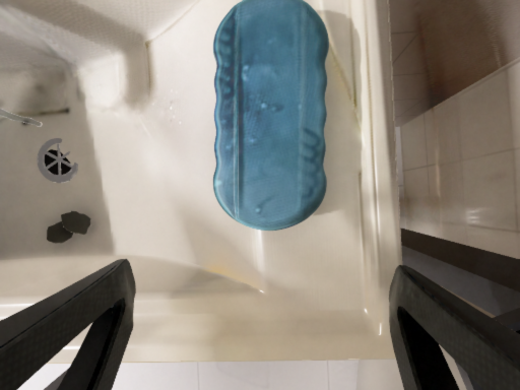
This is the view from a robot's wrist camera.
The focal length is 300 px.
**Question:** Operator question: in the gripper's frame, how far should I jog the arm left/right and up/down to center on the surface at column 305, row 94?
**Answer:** Shift 2 centimetres to the right and 4 centimetres up.

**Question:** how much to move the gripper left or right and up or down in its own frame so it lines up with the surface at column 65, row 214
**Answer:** The sideways and vertical offset from the gripper's axis to the surface at column 65, row 214 is 19 centimetres to the left and 9 centimetres down.

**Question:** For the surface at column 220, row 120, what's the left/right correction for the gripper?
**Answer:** Roughly 2 centimetres to the left.

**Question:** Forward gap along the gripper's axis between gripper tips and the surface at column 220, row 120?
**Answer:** About 9 centimetres.

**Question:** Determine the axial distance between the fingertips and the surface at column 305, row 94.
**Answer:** Close to 9 centimetres.

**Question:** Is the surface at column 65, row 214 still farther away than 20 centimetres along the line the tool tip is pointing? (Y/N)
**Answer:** N

